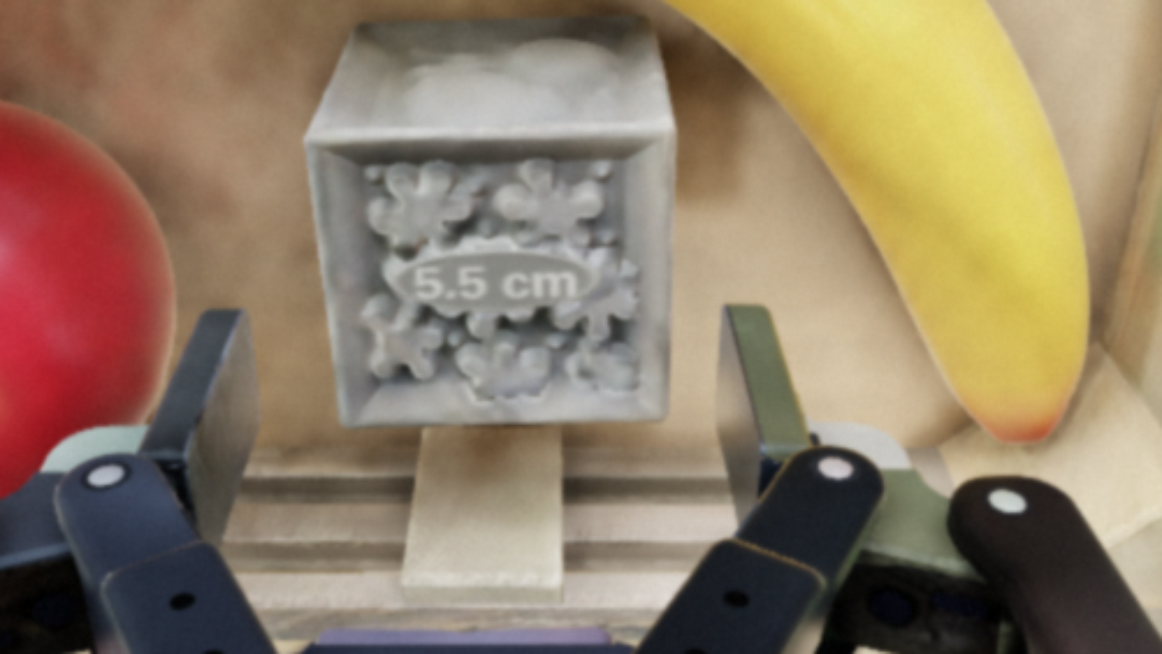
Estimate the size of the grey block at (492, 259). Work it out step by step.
Physical size ~ 7.4 cm
Opposite edges: (487, 18), (497, 424)
Apparent size = sqrt((497 - 487)**2 + (424 - 18)**2) = 406 px
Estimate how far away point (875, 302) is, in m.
0.261
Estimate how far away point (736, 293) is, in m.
0.260
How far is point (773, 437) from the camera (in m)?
0.157
